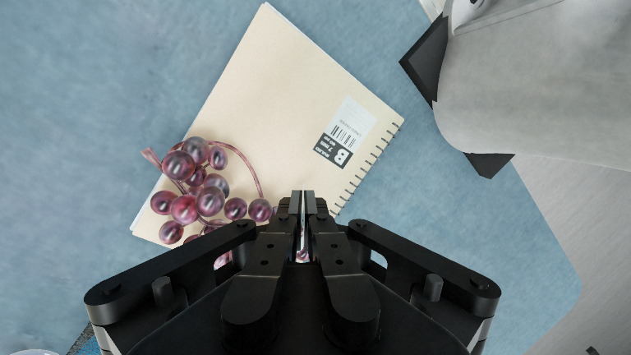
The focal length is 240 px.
i need the depth for the mesh pen cup located at 85,331 Answer: 20.1 centimetres.
i need the depth for the surface at 468,52 Answer: 18.9 centimetres.
How far off is the surface at 495,43 from whoever took this picture? Answer: 17.0 centimetres.
